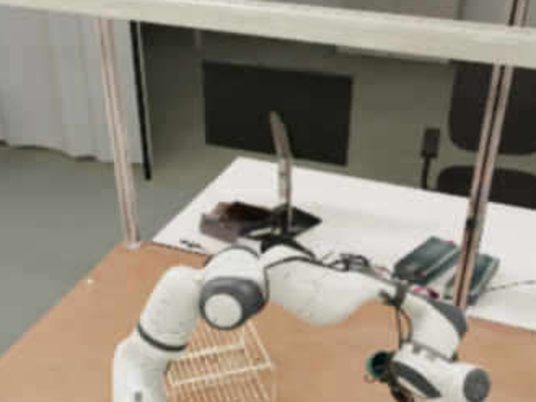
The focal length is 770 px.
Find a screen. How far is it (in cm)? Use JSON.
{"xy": [282, 114], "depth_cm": 255.8}
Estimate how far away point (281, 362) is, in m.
2.222
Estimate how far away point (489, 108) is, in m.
1.935
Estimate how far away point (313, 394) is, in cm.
210.8
